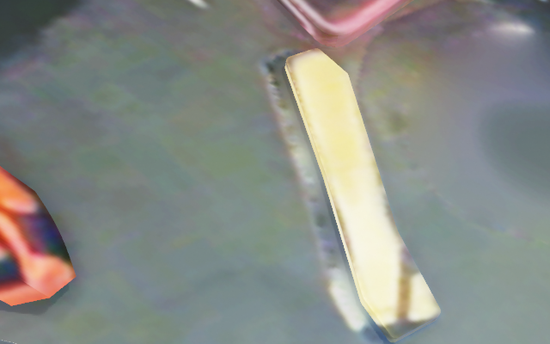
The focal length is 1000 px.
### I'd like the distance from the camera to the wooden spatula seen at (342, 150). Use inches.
The wooden spatula seen at (342, 150) sits about 14 in away.

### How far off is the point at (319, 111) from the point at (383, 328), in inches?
That's roughly 3 in.

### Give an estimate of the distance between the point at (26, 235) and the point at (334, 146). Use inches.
Roughly 4 in in a straight line.

